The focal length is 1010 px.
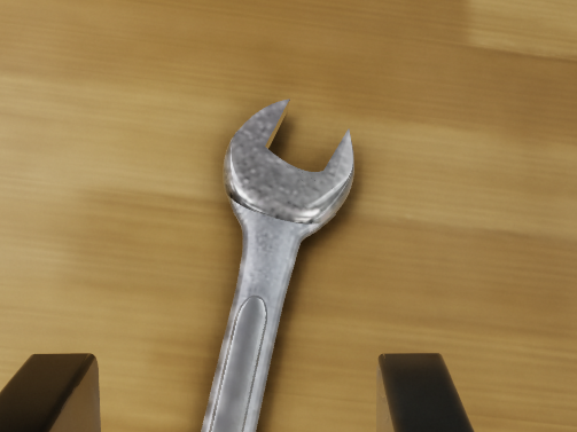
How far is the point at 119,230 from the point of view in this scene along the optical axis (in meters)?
0.227

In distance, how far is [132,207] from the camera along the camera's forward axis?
0.230 meters

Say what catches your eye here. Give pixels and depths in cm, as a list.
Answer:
- wrench [271, 183]: 22.8 cm

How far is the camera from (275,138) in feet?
0.797

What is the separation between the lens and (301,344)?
0.220 meters

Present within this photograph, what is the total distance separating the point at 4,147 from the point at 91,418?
0.139 m

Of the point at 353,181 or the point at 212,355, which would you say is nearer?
the point at 212,355

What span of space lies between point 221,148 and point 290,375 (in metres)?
0.058

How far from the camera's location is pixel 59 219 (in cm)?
22.7

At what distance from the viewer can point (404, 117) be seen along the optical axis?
249 mm

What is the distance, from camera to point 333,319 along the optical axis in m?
0.223

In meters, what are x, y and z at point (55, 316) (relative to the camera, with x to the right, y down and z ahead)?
(-0.050, 0.022, 0.217)

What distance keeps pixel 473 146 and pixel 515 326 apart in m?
0.047

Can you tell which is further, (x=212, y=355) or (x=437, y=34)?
(x=437, y=34)

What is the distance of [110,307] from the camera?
0.719 ft

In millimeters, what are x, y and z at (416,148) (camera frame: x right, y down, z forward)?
(31, -17, 246)

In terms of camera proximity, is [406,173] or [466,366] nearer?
[466,366]

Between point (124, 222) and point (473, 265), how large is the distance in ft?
0.265
